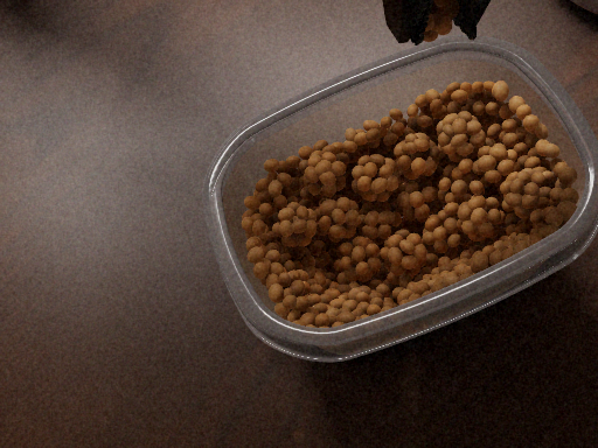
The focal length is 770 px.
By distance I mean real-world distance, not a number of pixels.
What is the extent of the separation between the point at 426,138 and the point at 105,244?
0.603ft

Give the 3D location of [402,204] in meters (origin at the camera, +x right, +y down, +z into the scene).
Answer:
(0.048, -0.009, 0.359)

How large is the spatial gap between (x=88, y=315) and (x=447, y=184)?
0.646 ft

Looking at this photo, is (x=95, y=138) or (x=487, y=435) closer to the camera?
(x=487, y=435)

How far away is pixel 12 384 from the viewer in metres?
0.392

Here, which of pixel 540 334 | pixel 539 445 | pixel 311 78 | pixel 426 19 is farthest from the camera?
pixel 311 78

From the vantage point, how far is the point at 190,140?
44.0 cm

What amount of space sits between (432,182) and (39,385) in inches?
8.76

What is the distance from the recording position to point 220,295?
1.286 feet

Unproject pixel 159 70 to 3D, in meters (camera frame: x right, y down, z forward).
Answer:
(-0.085, -0.094, 0.468)

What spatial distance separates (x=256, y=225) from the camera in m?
0.347

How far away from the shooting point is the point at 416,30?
0.863 ft

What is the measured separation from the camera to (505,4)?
440 millimetres

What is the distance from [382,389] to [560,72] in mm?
197

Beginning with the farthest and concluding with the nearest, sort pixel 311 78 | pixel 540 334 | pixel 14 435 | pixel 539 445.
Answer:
1. pixel 311 78
2. pixel 14 435
3. pixel 540 334
4. pixel 539 445

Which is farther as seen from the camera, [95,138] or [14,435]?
[95,138]

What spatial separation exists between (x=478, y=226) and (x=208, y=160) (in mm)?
164

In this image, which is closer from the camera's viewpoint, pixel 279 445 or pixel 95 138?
pixel 279 445

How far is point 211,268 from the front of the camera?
1.312 ft

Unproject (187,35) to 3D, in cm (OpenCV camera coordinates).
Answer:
(-6.9, -11.7, 47.6)

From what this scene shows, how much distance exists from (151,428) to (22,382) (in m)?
0.076

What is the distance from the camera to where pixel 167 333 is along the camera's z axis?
1.274ft

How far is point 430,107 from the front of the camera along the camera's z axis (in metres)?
0.355
